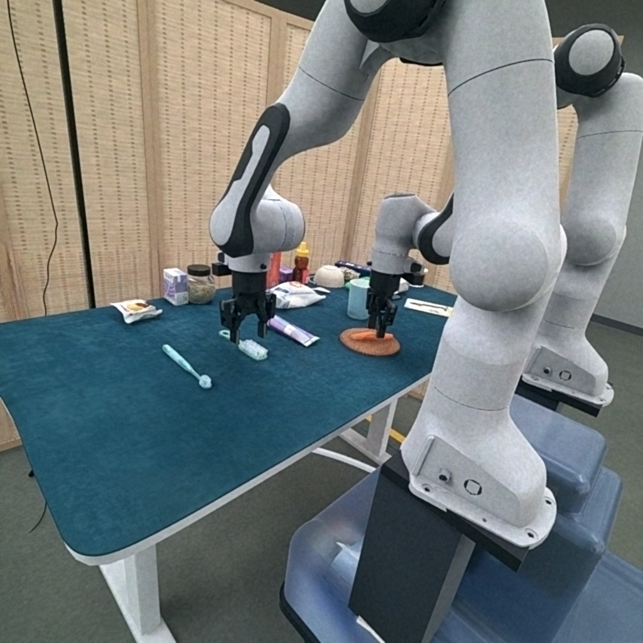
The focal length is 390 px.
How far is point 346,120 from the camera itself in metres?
0.58

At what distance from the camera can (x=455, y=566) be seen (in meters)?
0.59

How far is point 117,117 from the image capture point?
1.38 meters

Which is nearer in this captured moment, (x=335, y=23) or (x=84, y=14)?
(x=335, y=23)

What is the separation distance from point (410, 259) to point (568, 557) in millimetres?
626

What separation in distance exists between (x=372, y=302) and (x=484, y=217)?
59.3 cm

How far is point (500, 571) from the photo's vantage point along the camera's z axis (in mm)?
716

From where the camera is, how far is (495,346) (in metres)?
0.48

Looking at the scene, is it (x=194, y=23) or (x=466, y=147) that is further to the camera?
(x=194, y=23)

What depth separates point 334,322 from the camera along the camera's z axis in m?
1.11

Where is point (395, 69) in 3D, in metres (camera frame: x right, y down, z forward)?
(0.348, -1.188, 1.818)

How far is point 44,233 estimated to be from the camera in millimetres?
1350

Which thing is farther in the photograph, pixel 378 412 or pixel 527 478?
pixel 378 412

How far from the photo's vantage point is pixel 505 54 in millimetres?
387

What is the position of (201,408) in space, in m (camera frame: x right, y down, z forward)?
(-0.209, 0.152, 0.674)

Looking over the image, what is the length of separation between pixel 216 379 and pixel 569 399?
755mm

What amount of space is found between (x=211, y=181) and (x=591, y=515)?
1.67 m
